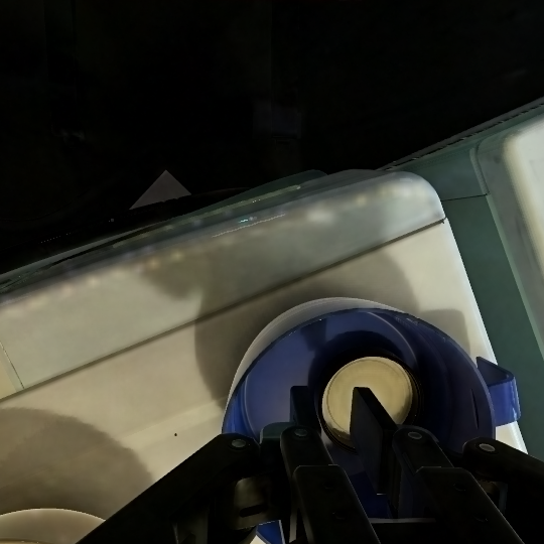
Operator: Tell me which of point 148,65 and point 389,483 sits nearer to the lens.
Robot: point 389,483
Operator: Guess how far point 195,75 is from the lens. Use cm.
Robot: 115.7 centimetres
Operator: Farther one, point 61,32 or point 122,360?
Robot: point 61,32
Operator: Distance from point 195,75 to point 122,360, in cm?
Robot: 114.0 centimetres
